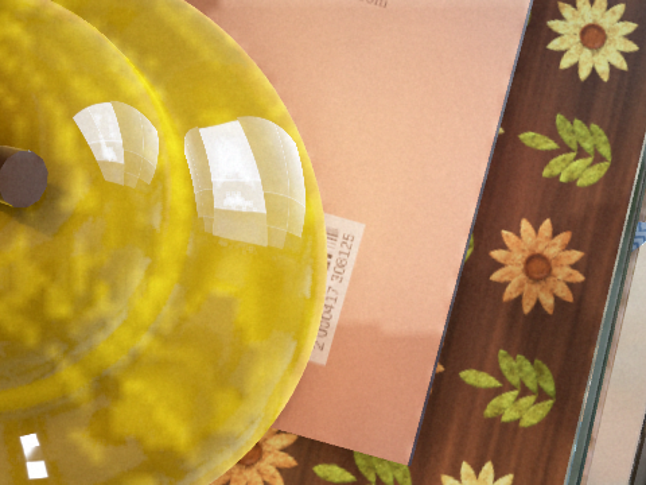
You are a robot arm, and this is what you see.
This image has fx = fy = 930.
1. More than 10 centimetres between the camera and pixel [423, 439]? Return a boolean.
True
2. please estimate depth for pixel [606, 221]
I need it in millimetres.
232 millimetres
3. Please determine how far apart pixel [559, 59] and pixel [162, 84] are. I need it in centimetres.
13.6 centimetres
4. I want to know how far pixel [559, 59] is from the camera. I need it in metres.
0.237 metres
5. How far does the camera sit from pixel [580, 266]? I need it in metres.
0.231 metres
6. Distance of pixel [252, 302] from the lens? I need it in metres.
0.137 metres
